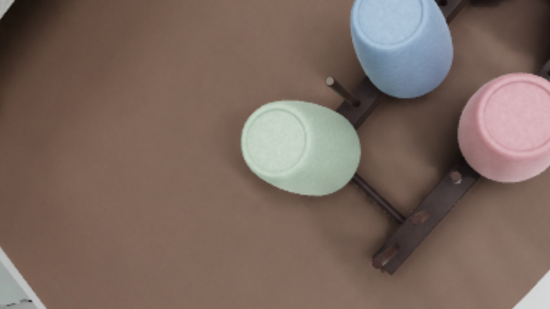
Query: the depth at the dark brown cup rack at pixel <419, 217>, in mm?
Result: 338 millimetres.
Query: Which lies at a shorter distance from the camera: the surface at <429, 81> or the surface at <425, 46>?
Result: The surface at <425, 46>.
Query: Am I right that the surface at <90, 301> is closer to the camera than the blue cup at pixel <387, 10>, or not? Write 1 for yes and 0 for no.
Result: 0
Query: What is the distance between the camera and the green cup at pixel <321, 153>, in mm?
Result: 365 millimetres.
Query: Judging from the image, how far is the green cup at pixel <321, 153> from the dark brown cup rack at pixel <419, 217>, in mm?
Result: 79 millimetres.
